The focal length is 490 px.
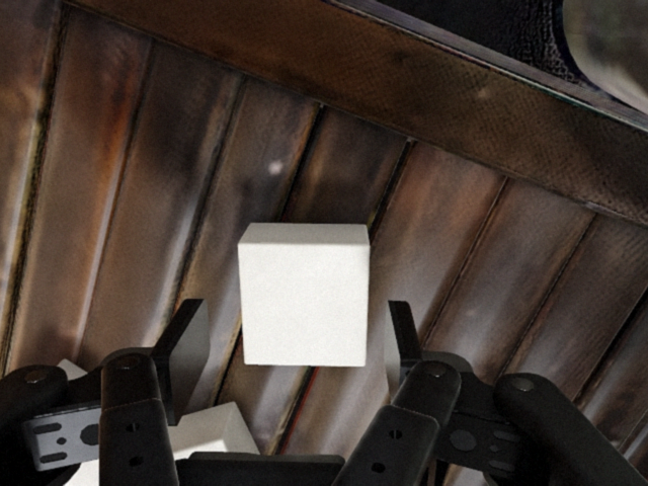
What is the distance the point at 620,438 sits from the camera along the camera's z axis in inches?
8.89

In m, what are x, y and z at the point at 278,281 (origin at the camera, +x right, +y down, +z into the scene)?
(-0.016, 0.014, 0.177)

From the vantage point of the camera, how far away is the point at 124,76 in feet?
0.594

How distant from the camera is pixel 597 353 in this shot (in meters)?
0.212

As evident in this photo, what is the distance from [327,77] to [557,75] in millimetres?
237

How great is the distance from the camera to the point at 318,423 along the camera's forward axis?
22.7 centimetres

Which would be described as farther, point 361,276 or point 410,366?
point 361,276

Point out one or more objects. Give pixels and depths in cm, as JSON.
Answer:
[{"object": "white block", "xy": [314, 312], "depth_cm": 18.0}]

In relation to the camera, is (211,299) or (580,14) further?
(580,14)

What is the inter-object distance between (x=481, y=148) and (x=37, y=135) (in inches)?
6.62

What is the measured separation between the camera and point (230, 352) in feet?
0.722

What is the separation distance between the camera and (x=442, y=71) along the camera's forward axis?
17.0cm

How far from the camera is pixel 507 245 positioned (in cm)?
19.7

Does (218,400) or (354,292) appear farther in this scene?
(218,400)

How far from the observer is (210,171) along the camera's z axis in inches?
7.60

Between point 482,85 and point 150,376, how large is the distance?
0.460 feet

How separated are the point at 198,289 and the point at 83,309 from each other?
0.171 feet

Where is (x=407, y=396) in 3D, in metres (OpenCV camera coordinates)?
(0.018, 0.033, 0.106)
